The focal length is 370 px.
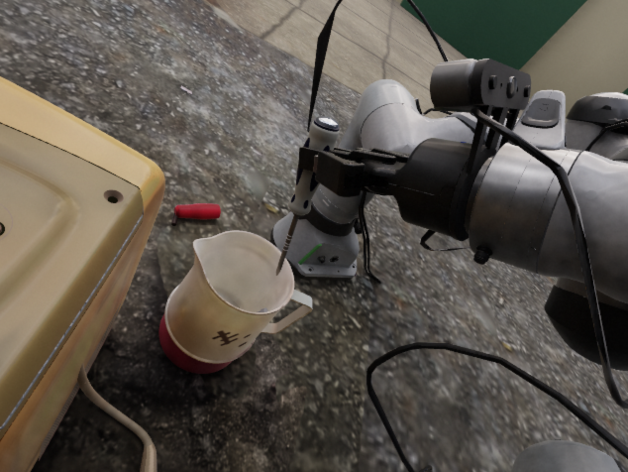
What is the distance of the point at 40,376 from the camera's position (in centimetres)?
22.0

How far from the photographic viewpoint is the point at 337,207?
713mm

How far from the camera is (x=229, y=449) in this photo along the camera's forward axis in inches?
21.34

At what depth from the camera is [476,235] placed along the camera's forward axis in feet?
0.857

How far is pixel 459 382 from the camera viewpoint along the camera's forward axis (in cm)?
88.9

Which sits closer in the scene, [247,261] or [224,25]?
[247,261]

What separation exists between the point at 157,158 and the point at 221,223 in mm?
207

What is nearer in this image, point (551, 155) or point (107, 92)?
point (551, 155)

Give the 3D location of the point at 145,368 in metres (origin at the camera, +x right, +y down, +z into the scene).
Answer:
(-0.250, 0.196, 0.550)

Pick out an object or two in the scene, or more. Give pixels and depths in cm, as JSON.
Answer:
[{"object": "white cable", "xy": [151, 454], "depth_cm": 45.8}, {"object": "yellow heater", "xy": [71, 129], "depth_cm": 30.5}, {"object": "white jug", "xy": [226, 282], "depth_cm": 62.0}]

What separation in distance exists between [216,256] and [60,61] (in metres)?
0.674

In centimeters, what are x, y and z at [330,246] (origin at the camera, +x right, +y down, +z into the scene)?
(3.5, 2.2, 78.3)

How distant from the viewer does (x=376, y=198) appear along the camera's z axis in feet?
4.010

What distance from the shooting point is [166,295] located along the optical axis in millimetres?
638

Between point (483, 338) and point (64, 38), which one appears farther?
point (483, 338)

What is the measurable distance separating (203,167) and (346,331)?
1.652 feet

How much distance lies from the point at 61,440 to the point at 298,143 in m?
0.943

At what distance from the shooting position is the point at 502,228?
24.5cm
